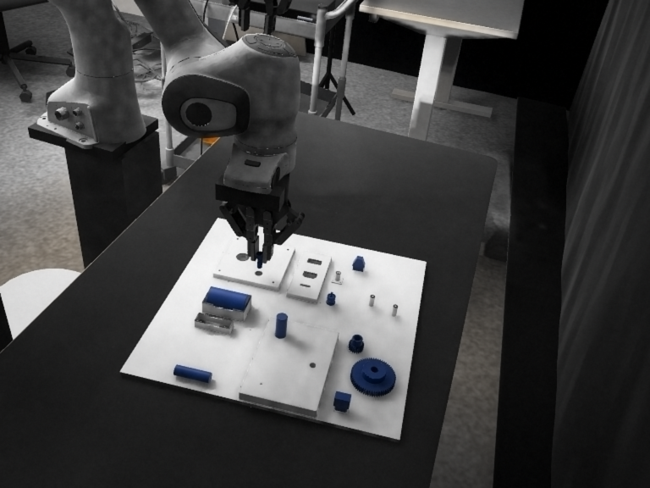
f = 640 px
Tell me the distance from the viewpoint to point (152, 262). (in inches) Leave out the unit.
42.0
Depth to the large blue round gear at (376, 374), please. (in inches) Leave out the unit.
34.8
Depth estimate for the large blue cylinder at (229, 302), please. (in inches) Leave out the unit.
37.7
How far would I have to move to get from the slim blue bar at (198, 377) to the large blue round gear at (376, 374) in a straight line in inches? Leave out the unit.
9.5
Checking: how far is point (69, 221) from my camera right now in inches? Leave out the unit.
94.6
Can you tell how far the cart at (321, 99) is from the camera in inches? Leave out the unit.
104.3
